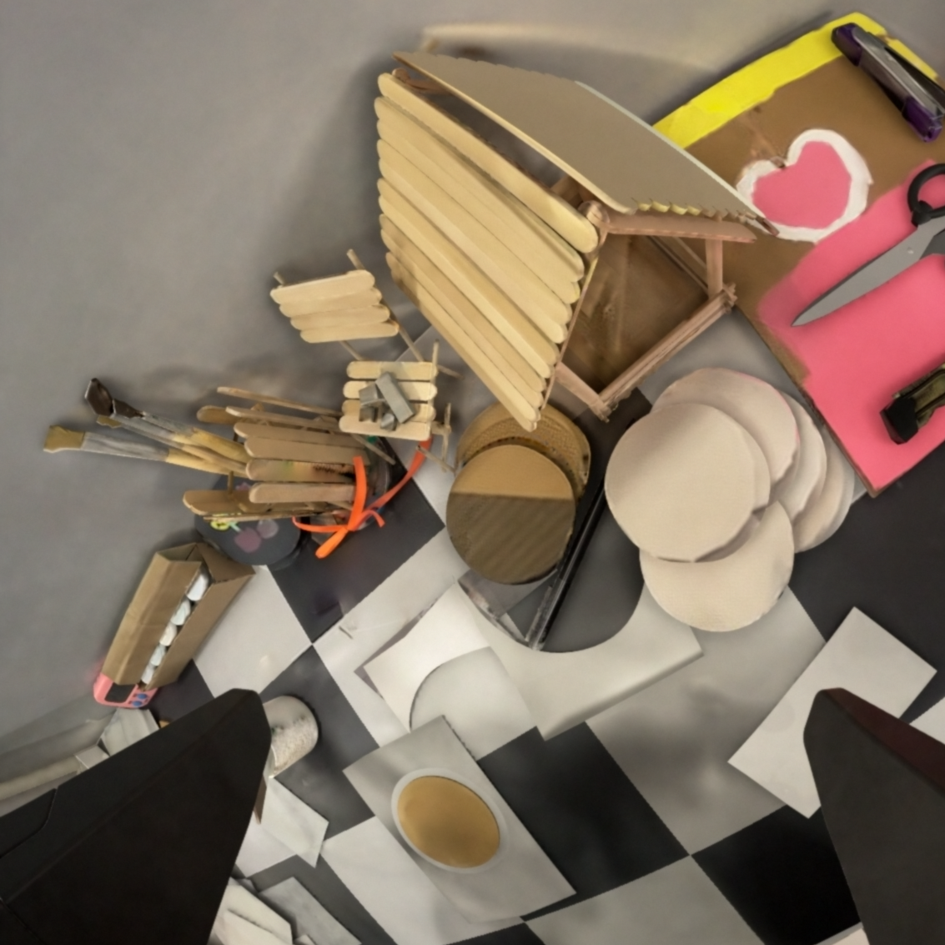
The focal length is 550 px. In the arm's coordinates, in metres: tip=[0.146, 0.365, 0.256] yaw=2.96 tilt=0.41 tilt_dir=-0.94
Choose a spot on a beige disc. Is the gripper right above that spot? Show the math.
Beige disc: pixel (706, 508)
Where the gripper would land: (658, 556)
Error right in the picture ~ 0.024 m
Error up in the picture ~ 0.026 m
Picture right, in the arm's axes = (cos(yaw), sin(yaw)) = (cos(2.96), sin(2.96)) = (-0.984, 0.181)
Picture up, in the arm's axes = (-sin(yaw), cos(yaw)) = (-0.181, -0.984)
Move = error right * picture right + error up * picture up = 0.024 * (-0.984, 0.181) + 0.026 * (-0.181, -0.984) = (-0.028, -0.021) m
Target = tip + move = (0.146, 0.365) + (-0.028, -0.021) = (0.118, 0.344) m
Length of the move = sqrt((-0.028)**2 + (-0.021)**2) = 0.035 m
Lined up (within 0.02 m)? 0.035 >= 0.02, so no
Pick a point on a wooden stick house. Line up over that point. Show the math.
Wooden stick house: pixel (550, 321)
Where the gripper would land: (658, 556)
Error right in the picture ~ -0.024 m
Error up in the picture ~ 0.088 m
Picture right, in the arm's axes = (cos(yaw), sin(yaw)) = (cos(2.96), sin(2.96)) = (-0.984, 0.181)
Picture up, in the arm's axes = (-sin(yaw), cos(yaw)) = (-0.181, -0.984)
Move = error right * picture right + error up * picture up = -0.024 * (-0.984, 0.181) + 0.088 * (-0.181, -0.984) = (0.008, -0.091) m
Target = tip + move = (0.146, 0.365) + (0.008, -0.091) = (0.154, 0.274) m
Length of the move = sqrt(0.008**2 + (-0.091)**2) = 0.091 m
Lined up already (within 0.02 m)? 0.091 >= 0.02, so no
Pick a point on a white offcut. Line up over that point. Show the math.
White offcut: pixel (650, 655)
Where the gripper would land: (658, 556)
Error right in the picture ~ -0.004 m
Error up in the picture ~ -0.057 m
Picture right, in the arm's axes = (cos(yaw), sin(yaw)) = (cos(2.96), sin(2.96)) = (-0.984, 0.181)
Picture up, in the arm's axes = (-sin(yaw), cos(yaw)) = (-0.181, -0.984)
Move = error right * picture right + error up * picture up = -0.004 * (-0.984, 0.181) + (-0.057) * (-0.181, -0.984) = (0.014, 0.055) m
Target = tip + move = (0.146, 0.365) + (0.014, 0.055) = (0.160, 0.420) m
Length of the move = sqrt(0.014**2 + 0.055**2) = 0.057 m
Lined up already (within 0.02 m)? 0.057 >= 0.02, so no
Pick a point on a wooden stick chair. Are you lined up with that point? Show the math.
Wooden stick chair: pixel (311, 311)
Where the gripper would land: (658, 556)
Error right in the picture ~ -0.146 m
Error up in the picture ~ 0.118 m
Picture right, in the arm's axes = (cos(yaw), sin(yaw)) = (cos(2.96), sin(2.96)) = (-0.984, 0.181)
Picture up, in the arm's axes = (-sin(yaw), cos(yaw)) = (-0.181, -0.984)
Move = error right * picture right + error up * picture up = -0.146 * (-0.984, 0.181) + 0.118 * (-0.181, -0.984) = (0.122, -0.143) m
Target = tip + move = (0.146, 0.365) + (0.122, -0.143) = (0.268, 0.222) m
Length of the move = sqrt(0.122**2 + (-0.143)**2) = 0.188 m
Lined up (within 0.02 m)? 0.188 >= 0.02, so no
